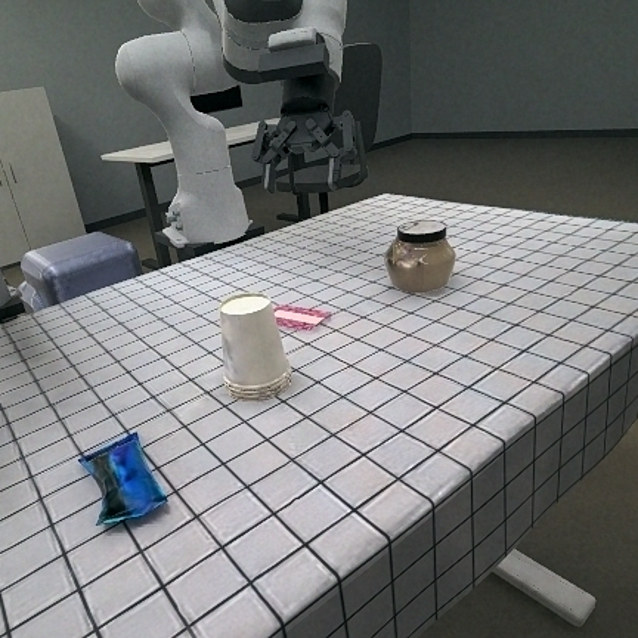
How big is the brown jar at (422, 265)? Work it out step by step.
Actual span ≈ 8.8 cm
Opposite edges: (385, 264), (453, 266)
Span in the image = √((453 - 385)² + (266 - 264)²) = 68 px
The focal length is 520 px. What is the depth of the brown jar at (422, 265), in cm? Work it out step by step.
Depth = focal length × actual span / span in the image = 520 × 8.8 / 68 = 67.3 cm
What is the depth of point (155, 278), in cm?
93.8
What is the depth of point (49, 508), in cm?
43.5
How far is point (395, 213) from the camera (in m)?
1.102
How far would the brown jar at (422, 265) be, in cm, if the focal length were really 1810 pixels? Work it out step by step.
Depth = focal length × actual span / span in the image = 1810 × 8.8 / 68 = 234.2 cm
